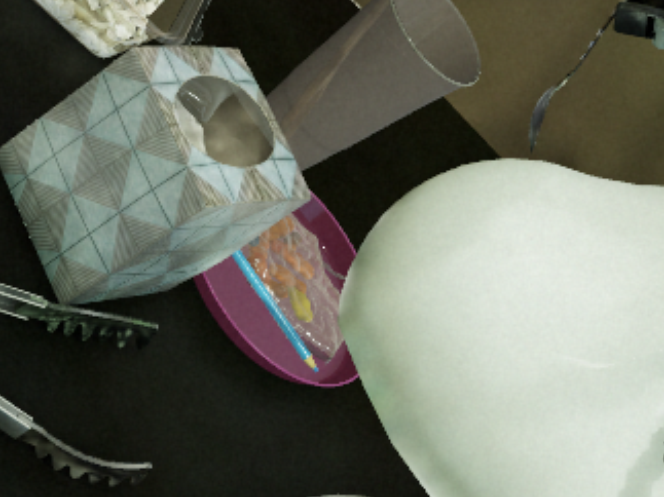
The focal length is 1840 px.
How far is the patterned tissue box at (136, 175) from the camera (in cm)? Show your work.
Real size ≈ 17.2 cm
Endpoints: (26, 230), (269, 109)
Size in the image = √((269 - 26)² + (230 - 109)²) = 271 px
Depth = focal length × real size / size in the image = 1840 × 17.2 / 271 = 116.8 cm
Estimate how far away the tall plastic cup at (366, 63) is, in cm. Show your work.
Real size ≈ 8.1 cm
Endpoints: (345, 22), (395, 120)
Size in the image = √((395 - 345)² + (120 - 22)²) = 110 px
Depth = focal length × real size / size in the image = 1840 × 8.1 / 110 = 135.5 cm
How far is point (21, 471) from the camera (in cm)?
105.0
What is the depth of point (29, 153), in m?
1.157
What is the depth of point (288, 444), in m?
1.249
